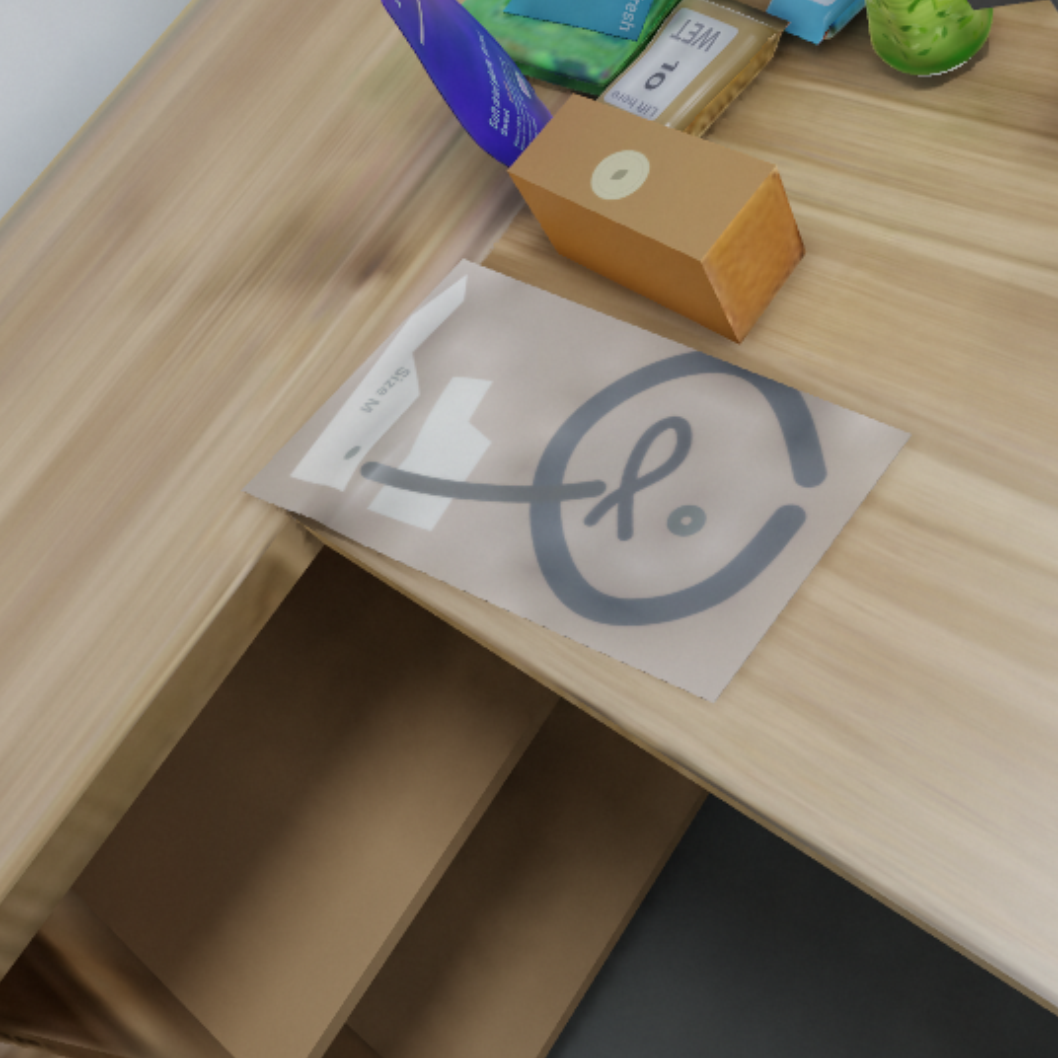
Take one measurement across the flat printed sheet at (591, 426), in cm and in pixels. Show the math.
Real size ≈ 17.6 cm
Edge pixels: (509, 611), (637, 327)
Apparent size = sqrt((637 - 509)^2 + (611 - 327)^2) = 312 px
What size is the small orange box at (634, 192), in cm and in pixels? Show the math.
Real size ≈ 16.2 cm
Edge pixels: (533, 141), (791, 272)
Apparent size = sqrt((791 - 533)^2 + (272 - 141)^2) = 289 px
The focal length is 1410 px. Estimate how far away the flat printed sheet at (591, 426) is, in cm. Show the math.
Distance from the camera = focal length * real size / apparent size = 1410 * 17.6 / 312 = 79.5 cm
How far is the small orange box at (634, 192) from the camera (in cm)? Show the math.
Distance from the camera = focal length * real size / apparent size = 1410 * 16.2 / 289 = 79.0 cm
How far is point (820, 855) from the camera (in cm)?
60.3
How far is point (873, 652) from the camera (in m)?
0.639
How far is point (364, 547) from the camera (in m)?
0.787
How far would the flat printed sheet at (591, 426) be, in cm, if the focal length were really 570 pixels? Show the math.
Distance from the camera = focal length * real size / apparent size = 570 * 17.6 / 312 = 32.2 cm
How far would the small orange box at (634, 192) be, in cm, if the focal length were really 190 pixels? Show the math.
Distance from the camera = focal length * real size / apparent size = 190 * 16.2 / 289 = 10.7 cm
